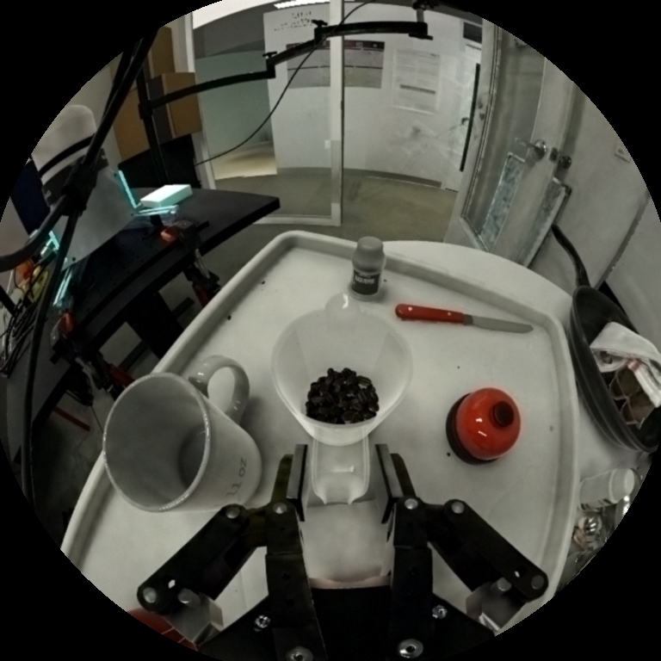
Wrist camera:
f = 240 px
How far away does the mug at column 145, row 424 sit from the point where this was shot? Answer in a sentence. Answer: The estimated depth of the mug at column 145, row 424 from the camera is 4.9 inches.
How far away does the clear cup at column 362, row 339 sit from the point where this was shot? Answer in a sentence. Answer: The estimated depth of the clear cup at column 362, row 339 from the camera is 6.9 inches.
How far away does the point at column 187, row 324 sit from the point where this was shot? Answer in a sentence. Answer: The estimated depth of the point at column 187, row 324 from the camera is 47.8 inches.
